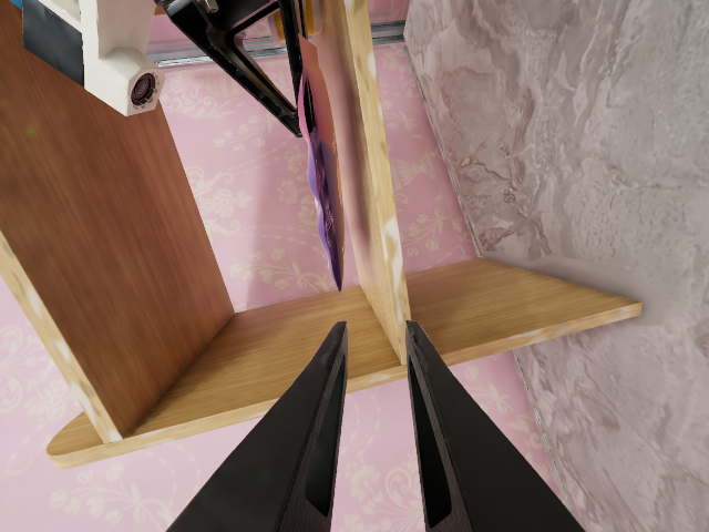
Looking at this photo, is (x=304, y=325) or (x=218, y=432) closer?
(x=304, y=325)

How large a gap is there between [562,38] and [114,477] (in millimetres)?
743

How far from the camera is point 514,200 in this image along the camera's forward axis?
0.951 ft

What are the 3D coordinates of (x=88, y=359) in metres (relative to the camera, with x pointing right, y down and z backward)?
(-0.169, 0.059, -0.142)

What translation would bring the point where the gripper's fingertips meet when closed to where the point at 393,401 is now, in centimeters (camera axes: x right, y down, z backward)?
(5.2, 18.7, -25.3)

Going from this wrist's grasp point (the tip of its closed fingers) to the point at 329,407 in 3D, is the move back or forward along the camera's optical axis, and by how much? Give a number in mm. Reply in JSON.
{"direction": "back", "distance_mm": 17}

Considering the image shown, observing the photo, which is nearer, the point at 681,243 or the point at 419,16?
the point at 681,243

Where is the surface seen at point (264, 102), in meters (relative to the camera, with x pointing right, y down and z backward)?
(-0.056, -0.101, -0.138)

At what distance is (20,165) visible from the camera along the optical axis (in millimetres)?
130

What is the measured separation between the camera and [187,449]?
1.085 feet

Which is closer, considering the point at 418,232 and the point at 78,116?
the point at 78,116

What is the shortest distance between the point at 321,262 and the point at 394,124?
329 millimetres

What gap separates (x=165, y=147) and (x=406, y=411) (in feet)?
1.601

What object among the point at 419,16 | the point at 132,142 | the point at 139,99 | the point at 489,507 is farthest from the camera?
the point at 419,16

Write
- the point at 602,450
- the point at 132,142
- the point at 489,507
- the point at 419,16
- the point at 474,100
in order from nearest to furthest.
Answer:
the point at 489,507 → the point at 132,142 → the point at 602,450 → the point at 474,100 → the point at 419,16

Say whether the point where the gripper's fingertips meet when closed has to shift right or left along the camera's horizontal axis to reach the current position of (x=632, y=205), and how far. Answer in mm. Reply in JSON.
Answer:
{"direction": "right", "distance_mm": 214}

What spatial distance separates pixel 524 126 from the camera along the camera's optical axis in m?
0.256

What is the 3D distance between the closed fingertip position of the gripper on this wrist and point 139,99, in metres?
0.206

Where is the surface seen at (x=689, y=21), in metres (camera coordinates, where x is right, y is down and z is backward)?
(0.206, -0.150, -0.138)

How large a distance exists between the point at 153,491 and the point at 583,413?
0.574m

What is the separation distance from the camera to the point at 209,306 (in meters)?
0.284

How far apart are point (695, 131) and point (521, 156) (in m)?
0.132

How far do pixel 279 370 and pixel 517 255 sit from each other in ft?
1.062

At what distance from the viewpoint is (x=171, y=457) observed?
0.328m

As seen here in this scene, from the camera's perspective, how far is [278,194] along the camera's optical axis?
423 millimetres

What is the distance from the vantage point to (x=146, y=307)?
193 mm

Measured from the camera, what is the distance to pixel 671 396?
183 millimetres
